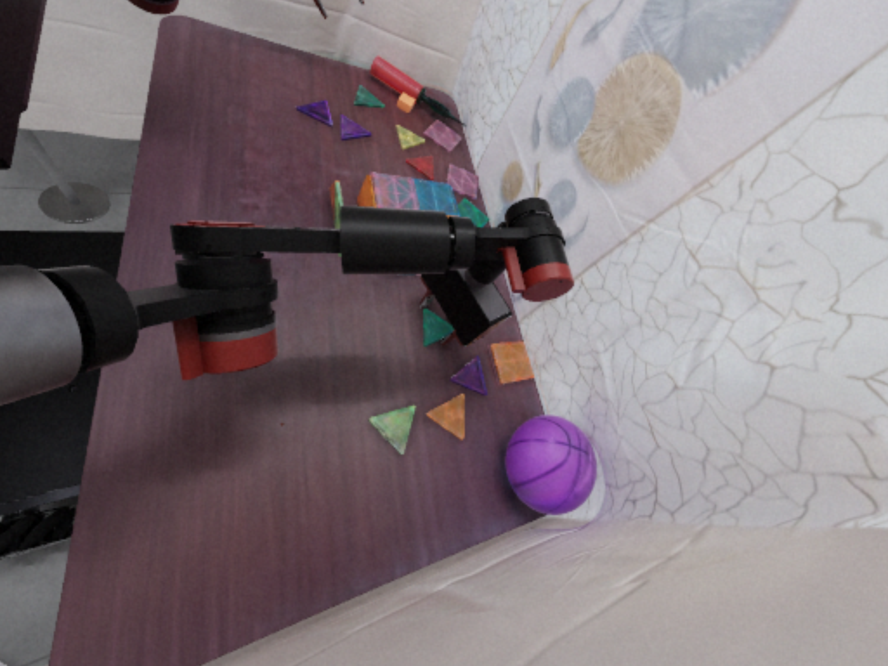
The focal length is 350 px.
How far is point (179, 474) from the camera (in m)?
0.40
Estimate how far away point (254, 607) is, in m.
0.38
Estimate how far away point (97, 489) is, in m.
0.37
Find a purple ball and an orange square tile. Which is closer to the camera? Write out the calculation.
Purple ball: pixel (547, 470), depth ~ 47.3 cm
Orange square tile: pixel (514, 361), depth ~ 66.3 cm
Depths: 47.3 < 66.3
Answer: purple ball
